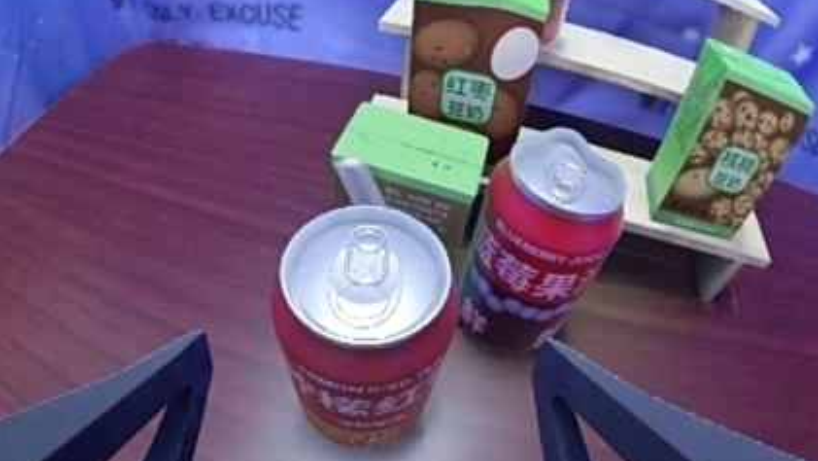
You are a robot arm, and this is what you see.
How wide is the red can located at x=333, y=314, for grasping purposes?
[A] 6 centimetres
[B] 9 centimetres
[A] 6 centimetres
